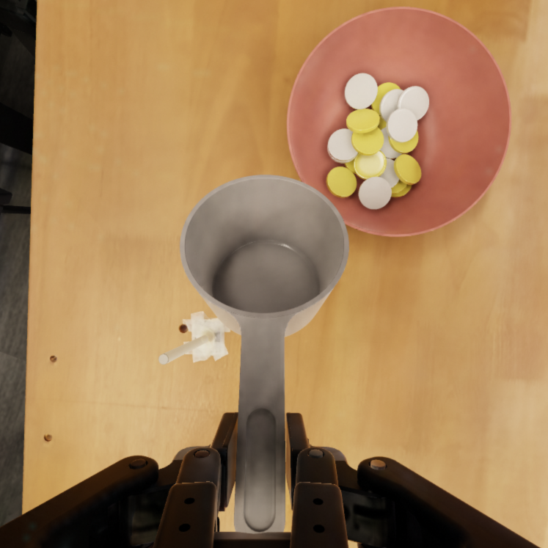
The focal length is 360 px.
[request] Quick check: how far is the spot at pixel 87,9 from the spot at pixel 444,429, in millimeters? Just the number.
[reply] 523
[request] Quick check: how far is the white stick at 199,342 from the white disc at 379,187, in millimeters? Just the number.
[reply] 212
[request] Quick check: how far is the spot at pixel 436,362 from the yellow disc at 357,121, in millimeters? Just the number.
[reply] 240
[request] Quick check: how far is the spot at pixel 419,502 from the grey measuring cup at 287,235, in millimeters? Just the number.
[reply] 170
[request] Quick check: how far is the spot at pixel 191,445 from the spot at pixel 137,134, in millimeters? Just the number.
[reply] 306
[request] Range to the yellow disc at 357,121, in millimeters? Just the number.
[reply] 318
